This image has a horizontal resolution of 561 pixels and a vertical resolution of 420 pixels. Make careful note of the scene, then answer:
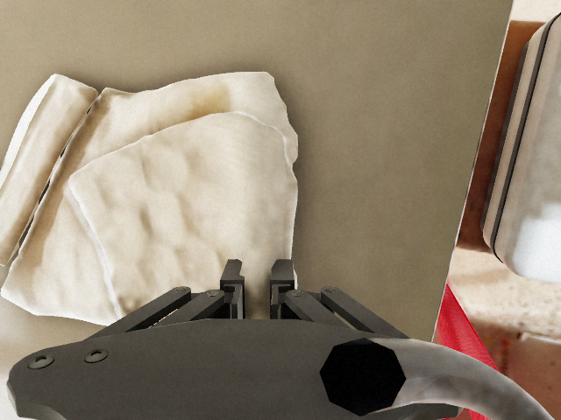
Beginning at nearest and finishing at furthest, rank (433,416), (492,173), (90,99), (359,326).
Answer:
(433,416) < (359,326) < (90,99) < (492,173)

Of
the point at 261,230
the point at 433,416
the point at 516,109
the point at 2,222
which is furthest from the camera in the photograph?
the point at 516,109

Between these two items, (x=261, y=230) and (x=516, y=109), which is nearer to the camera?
(x=261, y=230)

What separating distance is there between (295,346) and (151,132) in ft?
0.402

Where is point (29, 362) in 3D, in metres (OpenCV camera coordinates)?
(-0.049, 0.030, 0.074)

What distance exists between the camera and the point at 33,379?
0.070m

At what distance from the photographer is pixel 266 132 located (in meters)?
0.136

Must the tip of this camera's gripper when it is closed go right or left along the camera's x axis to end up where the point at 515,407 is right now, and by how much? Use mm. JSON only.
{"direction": "right", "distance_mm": 23}

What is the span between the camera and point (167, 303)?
105mm

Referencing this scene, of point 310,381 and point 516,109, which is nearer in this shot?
point 310,381

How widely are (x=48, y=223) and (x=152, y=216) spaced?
0.235 feet

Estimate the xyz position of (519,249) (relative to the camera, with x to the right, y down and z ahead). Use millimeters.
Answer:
(445, 74, 701)

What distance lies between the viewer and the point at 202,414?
6.1cm

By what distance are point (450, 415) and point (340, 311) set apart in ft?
0.135

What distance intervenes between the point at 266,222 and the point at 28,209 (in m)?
0.133

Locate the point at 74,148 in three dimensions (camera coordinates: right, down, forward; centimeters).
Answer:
(-10.0, -3.0, 18.3)

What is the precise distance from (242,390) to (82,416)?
0.026 meters

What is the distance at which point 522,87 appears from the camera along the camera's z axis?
30.68 inches

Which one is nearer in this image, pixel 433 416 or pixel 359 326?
pixel 433 416

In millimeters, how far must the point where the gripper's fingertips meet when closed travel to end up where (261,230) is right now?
22

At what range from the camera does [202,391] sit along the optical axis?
0.067 m

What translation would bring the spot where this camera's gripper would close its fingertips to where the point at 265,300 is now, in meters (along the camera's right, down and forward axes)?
(0.003, 0.004, -0.018)

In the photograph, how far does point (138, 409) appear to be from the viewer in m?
0.062

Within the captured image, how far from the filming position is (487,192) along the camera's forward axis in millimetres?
931

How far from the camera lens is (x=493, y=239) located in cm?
79.5

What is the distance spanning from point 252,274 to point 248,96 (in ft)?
0.215

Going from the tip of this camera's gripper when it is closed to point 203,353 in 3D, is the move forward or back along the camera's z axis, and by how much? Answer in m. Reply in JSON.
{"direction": "back", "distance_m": 0.066}
